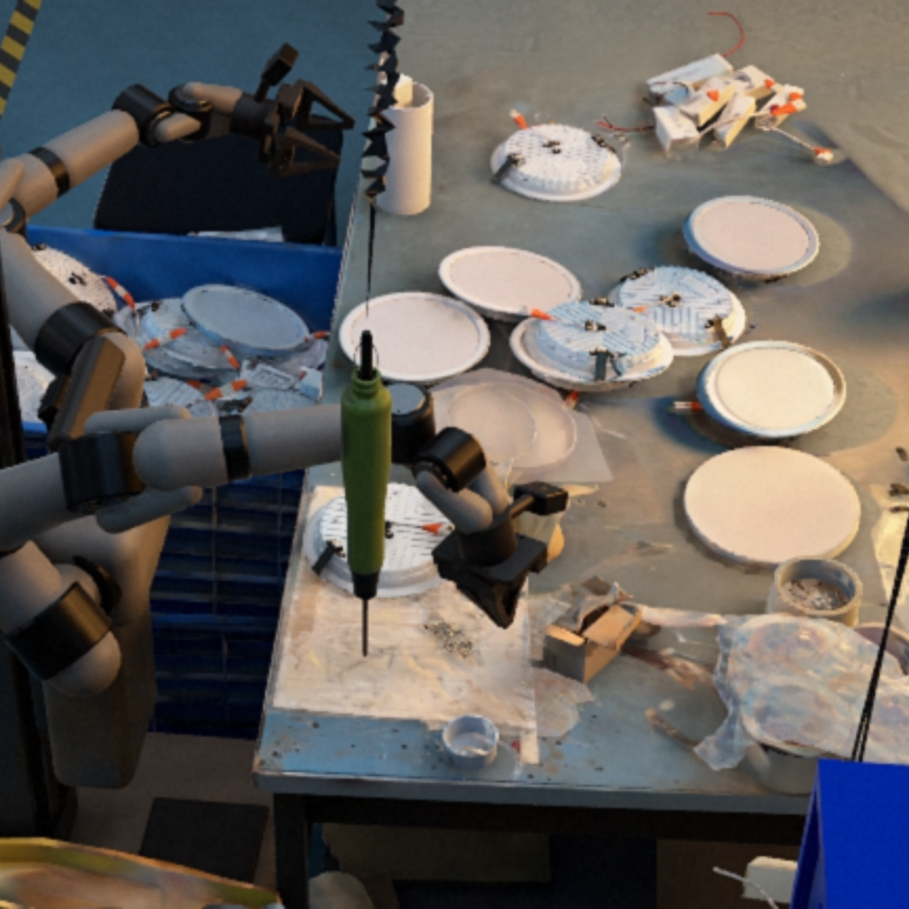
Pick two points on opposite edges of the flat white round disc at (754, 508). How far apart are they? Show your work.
Real size ≈ 19.9 cm
Edges: (683, 508), (860, 508)
Size in the image = 860 - 683 = 177 px
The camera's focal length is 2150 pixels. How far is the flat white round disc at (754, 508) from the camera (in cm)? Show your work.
Distance = focal length × real size / size in the image = 2150 × 19.9 / 177 = 241.7 cm
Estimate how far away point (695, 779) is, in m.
2.119
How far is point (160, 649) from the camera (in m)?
2.932
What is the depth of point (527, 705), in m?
2.169
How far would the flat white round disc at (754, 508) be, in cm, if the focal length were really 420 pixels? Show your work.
Distance = focal length × real size / size in the image = 420 × 19.9 / 177 = 47.2 cm
